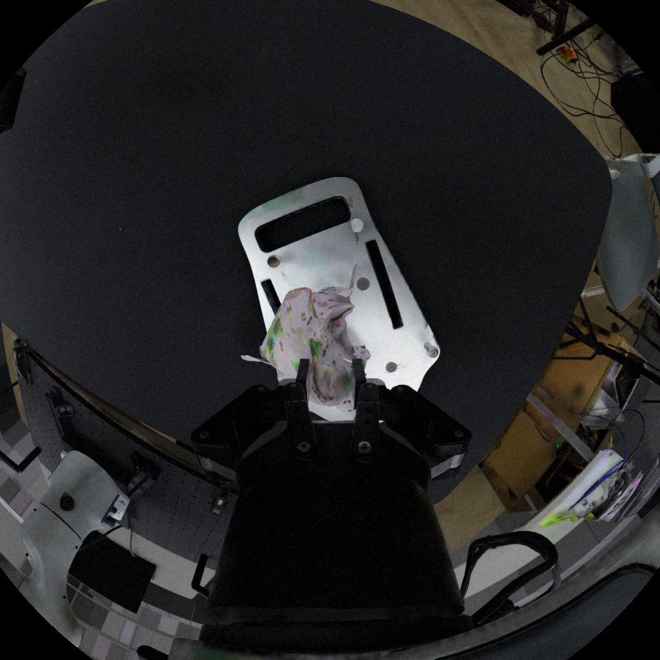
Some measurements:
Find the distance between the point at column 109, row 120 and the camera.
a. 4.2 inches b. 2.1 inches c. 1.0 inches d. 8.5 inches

d

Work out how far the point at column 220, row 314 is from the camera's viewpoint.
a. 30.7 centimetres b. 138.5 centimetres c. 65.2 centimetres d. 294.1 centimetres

a

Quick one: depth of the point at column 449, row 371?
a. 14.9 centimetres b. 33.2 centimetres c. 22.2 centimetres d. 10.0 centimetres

b

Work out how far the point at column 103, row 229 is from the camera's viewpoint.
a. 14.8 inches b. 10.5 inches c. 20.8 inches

b

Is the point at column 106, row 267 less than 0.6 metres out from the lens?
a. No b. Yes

b

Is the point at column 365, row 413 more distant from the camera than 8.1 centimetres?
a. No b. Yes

b

